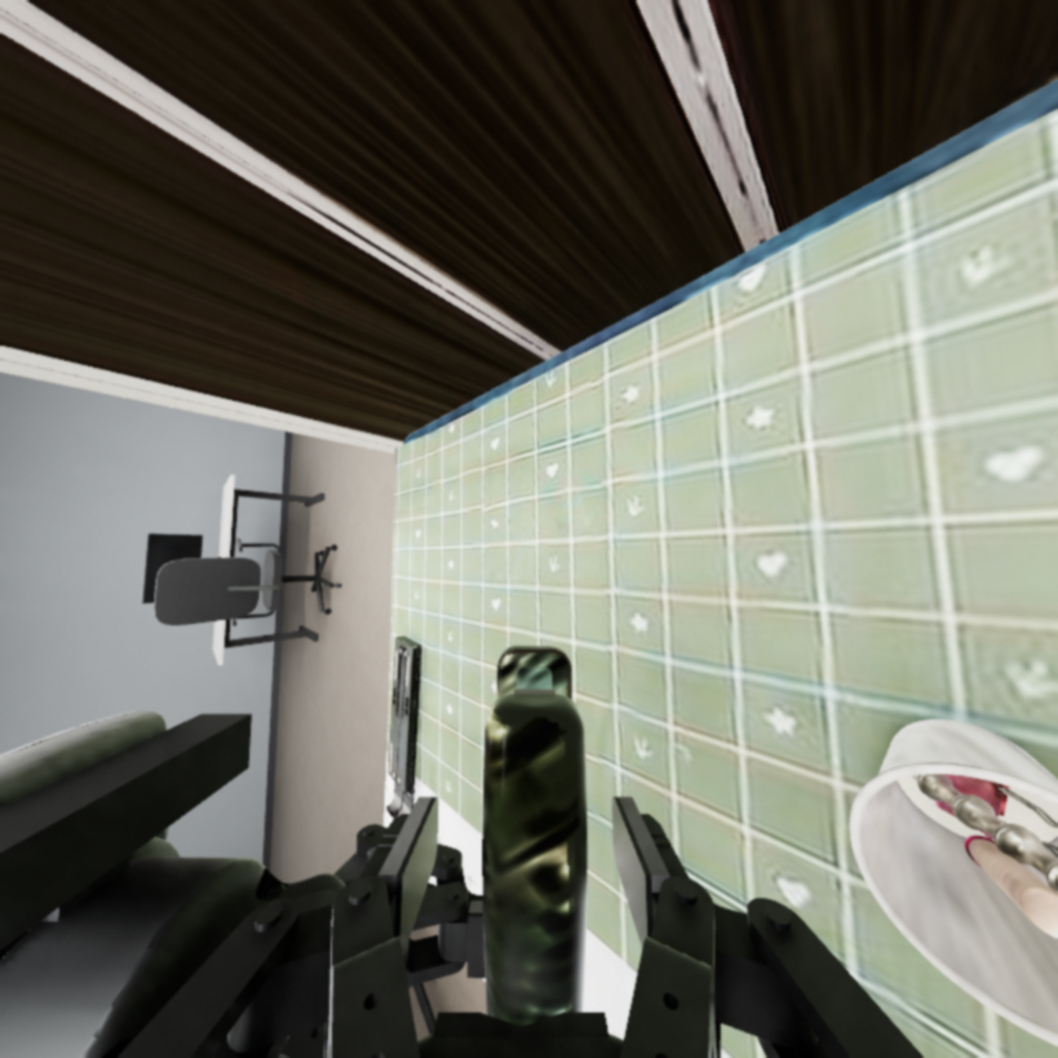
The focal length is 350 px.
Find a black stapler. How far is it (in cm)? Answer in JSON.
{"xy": [515, 936], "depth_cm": 9.2}
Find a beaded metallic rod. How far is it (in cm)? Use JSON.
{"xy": [1015, 839], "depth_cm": 12.7}
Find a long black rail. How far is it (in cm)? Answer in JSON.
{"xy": [411, 681], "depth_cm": 53.1}
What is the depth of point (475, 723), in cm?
44.0
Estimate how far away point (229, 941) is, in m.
0.076
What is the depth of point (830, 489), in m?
0.210
